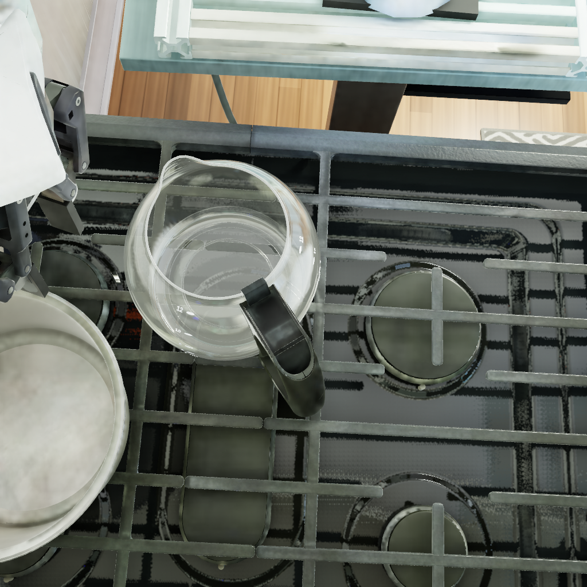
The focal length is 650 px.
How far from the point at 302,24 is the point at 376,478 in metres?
0.481

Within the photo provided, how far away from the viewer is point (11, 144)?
23.9 centimetres

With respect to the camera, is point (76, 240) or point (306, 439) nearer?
point (306, 439)

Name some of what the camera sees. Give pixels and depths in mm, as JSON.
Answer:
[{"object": "glass coffee pot", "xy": [208, 199], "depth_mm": 567}, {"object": "stove", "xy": [523, 160], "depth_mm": 620}]

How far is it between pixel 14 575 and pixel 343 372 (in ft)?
1.072

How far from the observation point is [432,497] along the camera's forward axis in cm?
59.6

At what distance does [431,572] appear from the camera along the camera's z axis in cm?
55.8

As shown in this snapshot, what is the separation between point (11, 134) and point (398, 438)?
466mm

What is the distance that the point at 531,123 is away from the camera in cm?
168.9

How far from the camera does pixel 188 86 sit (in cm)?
167.9

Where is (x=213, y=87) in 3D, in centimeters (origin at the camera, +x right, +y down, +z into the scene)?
(-20.6, -52.9, 168.0)

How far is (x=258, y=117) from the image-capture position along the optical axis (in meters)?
1.664

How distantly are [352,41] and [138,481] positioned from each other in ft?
1.633

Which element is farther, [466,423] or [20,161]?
[466,423]

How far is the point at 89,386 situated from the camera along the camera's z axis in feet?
1.794

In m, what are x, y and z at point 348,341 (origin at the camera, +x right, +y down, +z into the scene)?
(0.054, 0.047, 0.633)

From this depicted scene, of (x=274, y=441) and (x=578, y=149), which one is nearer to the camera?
(x=274, y=441)

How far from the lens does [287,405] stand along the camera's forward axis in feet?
2.004
